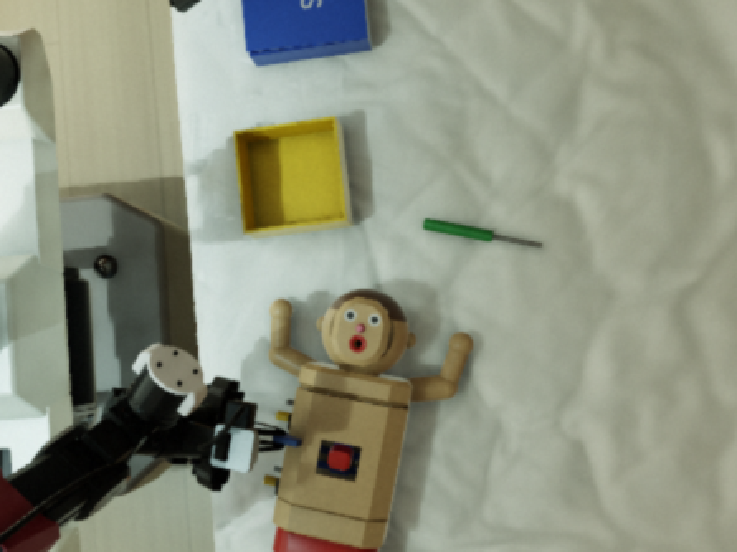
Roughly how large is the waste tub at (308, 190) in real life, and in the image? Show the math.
Physical size ≈ 13.5 cm
Edge pixels: (286, 122), (298, 232)
Apparent size = √((298 − 286)² + (232 − 122)²) = 111 px
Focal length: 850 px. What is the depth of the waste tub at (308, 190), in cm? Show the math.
Distance = focal length × physical size ÷ apparent size = 850 × 13.5 ÷ 111 = 103.4 cm
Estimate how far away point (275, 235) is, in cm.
107.3
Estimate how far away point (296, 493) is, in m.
0.968
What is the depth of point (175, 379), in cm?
81.3
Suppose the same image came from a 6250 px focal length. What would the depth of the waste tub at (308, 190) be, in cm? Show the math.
Distance = focal length × physical size ÷ apparent size = 6250 × 13.5 ÷ 111 = 760.1 cm
